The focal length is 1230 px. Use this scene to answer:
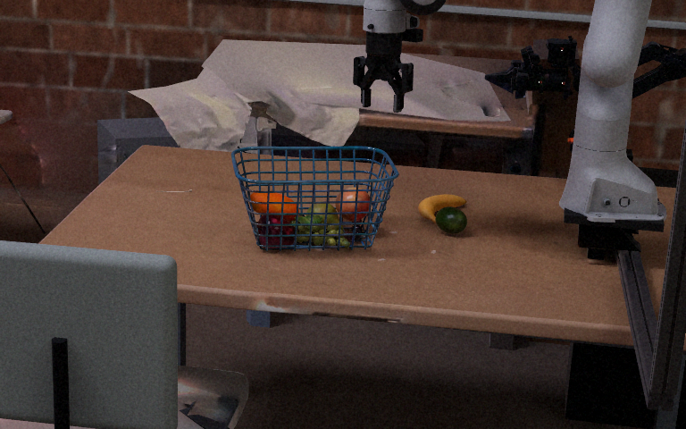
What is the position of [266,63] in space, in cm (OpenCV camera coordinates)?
(-26.4, -52.4, 426.0)

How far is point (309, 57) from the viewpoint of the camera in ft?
14.30

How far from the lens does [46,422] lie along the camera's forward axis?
7.203ft

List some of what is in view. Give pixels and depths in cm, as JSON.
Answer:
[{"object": "banana", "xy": [451, 200], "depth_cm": 288.1}, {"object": "basket", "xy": [235, 164], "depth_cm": 256.7}]

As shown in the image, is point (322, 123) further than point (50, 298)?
Yes

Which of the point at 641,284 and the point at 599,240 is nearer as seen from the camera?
the point at 641,284

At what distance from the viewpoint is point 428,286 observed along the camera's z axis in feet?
8.02

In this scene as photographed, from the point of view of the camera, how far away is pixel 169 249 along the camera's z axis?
101.36 inches

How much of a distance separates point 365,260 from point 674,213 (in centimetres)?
83.1

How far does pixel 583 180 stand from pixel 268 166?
91.0cm

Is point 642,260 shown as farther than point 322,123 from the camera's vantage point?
No

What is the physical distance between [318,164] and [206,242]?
0.64 meters

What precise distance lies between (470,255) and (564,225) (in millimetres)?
315

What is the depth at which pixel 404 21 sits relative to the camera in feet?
8.29

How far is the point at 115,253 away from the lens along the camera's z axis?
6.831 ft

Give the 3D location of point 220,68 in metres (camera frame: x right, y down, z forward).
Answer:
(-0.414, -0.492, 4.143)

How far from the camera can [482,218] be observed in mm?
2839

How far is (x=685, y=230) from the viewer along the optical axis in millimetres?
1879
